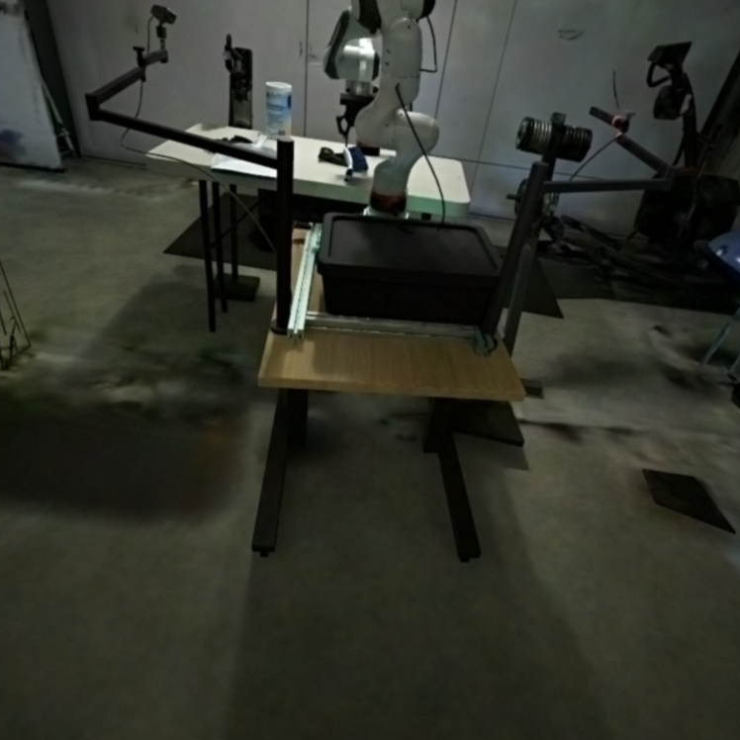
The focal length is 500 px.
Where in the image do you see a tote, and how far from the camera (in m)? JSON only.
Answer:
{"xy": [435, 284], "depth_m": 1.190}

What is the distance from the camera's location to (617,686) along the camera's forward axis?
4.520 feet

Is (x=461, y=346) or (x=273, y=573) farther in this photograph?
(x=273, y=573)

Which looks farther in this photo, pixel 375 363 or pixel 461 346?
pixel 461 346

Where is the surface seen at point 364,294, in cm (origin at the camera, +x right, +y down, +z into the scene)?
(-1.3, -18.5, 121.8)

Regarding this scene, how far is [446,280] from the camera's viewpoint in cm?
118.4

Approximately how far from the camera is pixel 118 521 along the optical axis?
160.1cm

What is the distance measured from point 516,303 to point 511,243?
1.176 m

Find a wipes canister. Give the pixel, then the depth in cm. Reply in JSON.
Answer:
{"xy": [281, 124], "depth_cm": 216.4}

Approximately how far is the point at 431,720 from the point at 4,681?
1064mm

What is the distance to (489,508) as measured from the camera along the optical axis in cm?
181.8

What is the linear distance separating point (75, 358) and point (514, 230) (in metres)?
1.984

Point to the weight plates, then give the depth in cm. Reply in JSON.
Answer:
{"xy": [527, 134], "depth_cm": 204.5}

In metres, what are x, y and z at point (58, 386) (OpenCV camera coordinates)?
(-1.286, 0.067, 2.060)

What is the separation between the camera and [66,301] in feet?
8.392

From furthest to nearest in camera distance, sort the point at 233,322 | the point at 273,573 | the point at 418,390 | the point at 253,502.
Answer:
the point at 233,322, the point at 253,502, the point at 273,573, the point at 418,390

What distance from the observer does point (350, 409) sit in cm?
215.8

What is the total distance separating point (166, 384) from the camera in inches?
84.50

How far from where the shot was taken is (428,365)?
47.27 inches

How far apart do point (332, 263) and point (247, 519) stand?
95.8 centimetres
